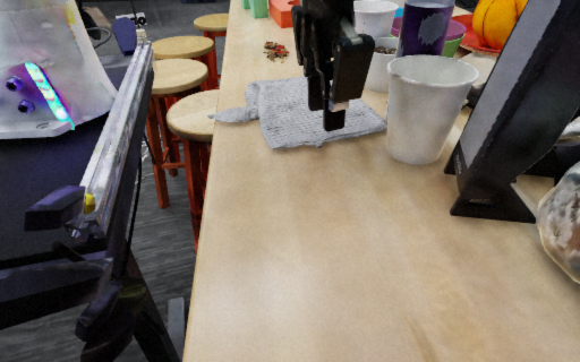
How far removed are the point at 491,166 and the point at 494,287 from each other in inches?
3.41

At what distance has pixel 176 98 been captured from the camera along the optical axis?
6.656 ft

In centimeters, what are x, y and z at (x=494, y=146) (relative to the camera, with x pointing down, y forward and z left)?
(-2.5, 24.8, -14.6)

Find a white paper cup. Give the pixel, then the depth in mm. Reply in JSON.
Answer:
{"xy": [421, 84], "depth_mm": 291}

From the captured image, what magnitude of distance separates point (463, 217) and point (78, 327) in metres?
0.316

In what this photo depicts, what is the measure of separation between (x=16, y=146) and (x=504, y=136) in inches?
22.03

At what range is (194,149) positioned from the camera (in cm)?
114.3

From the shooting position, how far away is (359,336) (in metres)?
0.212

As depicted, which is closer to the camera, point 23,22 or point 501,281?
point 501,281

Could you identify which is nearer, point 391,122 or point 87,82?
point 391,122

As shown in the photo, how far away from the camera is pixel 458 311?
223 millimetres

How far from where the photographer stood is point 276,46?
0.651 meters

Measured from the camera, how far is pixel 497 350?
203mm

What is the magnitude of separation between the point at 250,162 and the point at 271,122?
7.6 centimetres

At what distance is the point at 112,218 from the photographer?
355 millimetres

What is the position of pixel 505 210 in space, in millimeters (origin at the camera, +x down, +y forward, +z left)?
(24, 276, -173)

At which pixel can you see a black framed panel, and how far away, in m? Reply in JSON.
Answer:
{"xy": [493, 145], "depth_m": 0.248}

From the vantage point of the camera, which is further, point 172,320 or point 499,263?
point 172,320

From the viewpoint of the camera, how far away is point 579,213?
221 mm
